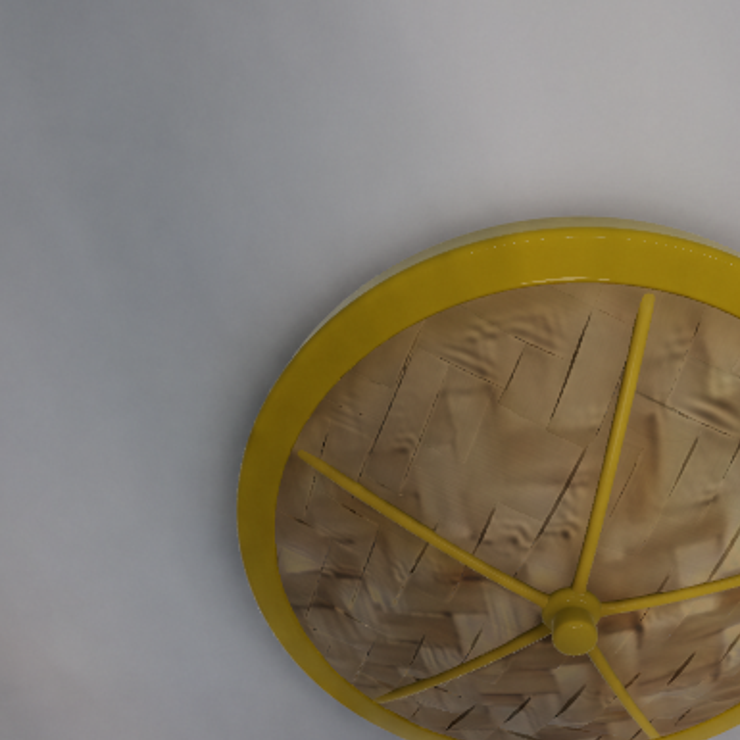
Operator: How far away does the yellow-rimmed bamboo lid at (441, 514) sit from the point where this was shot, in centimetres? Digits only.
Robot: 19.3
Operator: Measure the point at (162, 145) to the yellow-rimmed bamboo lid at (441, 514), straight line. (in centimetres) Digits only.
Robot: 12.6
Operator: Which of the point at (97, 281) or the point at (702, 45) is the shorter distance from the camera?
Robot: point at (702, 45)
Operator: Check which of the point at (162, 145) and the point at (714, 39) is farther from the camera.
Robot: point at (162, 145)
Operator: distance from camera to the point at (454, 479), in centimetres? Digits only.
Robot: 18.9
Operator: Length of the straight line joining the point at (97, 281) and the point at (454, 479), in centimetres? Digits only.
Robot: 12.1
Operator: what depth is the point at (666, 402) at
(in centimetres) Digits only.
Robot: 17.3
